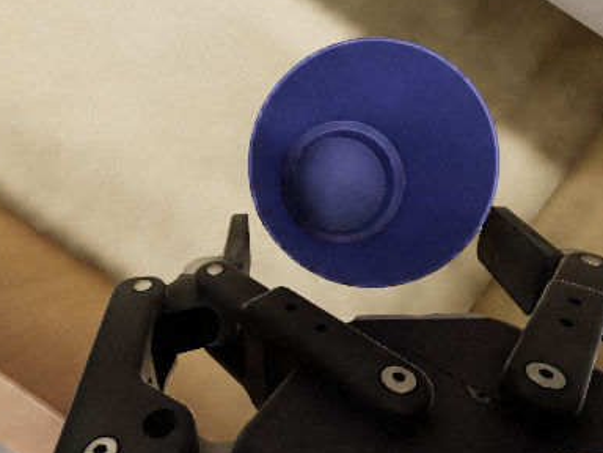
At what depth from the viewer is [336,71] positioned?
0.149 m

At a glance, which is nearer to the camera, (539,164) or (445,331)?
(445,331)

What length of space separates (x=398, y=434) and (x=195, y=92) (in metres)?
0.217

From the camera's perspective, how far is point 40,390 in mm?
118

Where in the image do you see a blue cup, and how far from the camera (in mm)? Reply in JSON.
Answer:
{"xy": [361, 118], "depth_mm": 189}

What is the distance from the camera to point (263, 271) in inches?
9.54

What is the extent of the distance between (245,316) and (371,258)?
80 millimetres

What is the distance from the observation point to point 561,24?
0.828 ft

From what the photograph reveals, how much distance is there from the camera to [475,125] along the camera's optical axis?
0.142 m

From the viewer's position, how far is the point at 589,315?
0.299 feet

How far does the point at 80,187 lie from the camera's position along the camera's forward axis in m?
0.235

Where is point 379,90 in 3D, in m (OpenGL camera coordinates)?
(0.028, 0.051, -0.164)

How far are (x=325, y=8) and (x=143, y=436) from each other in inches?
9.48

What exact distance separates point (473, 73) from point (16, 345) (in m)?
0.258

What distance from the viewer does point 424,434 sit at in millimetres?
71

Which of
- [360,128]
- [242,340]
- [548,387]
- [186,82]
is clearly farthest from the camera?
[186,82]

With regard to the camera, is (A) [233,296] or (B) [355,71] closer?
(A) [233,296]

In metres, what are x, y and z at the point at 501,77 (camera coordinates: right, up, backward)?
(0.111, 0.083, -0.251)
